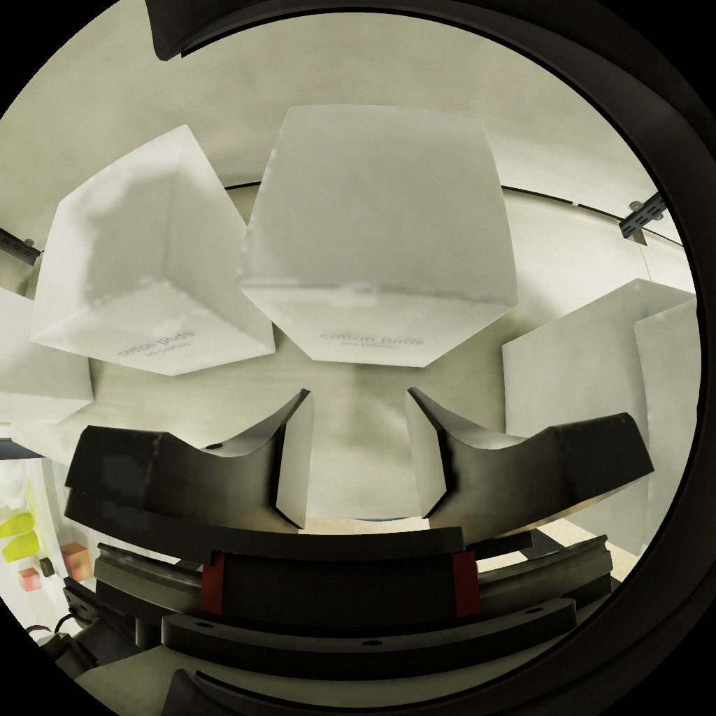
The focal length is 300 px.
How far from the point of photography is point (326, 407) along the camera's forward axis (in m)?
0.215

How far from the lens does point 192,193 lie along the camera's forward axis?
10.4 centimetres

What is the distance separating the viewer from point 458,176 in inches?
3.33

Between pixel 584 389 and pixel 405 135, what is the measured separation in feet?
0.461

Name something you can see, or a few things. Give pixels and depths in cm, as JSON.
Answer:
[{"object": "white box", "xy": [351, 187], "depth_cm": 8.4}]

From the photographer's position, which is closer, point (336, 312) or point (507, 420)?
point (336, 312)

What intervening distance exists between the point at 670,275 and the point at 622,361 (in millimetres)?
366

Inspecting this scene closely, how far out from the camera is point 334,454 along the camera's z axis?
0.688 feet

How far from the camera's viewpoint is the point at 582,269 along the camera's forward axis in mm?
232

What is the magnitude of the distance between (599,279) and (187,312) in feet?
1.155

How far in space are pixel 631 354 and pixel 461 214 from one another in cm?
9.1

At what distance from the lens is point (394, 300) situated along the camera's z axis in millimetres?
85

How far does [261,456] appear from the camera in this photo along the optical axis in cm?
7.5

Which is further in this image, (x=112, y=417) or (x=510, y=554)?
(x=510, y=554)

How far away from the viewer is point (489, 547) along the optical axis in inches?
2.54

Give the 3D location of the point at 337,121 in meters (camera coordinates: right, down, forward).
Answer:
(-0.008, -0.093, 0.090)

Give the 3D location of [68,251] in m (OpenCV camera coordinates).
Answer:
(-0.137, -0.050, 0.085)

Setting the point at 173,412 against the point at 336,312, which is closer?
the point at 336,312
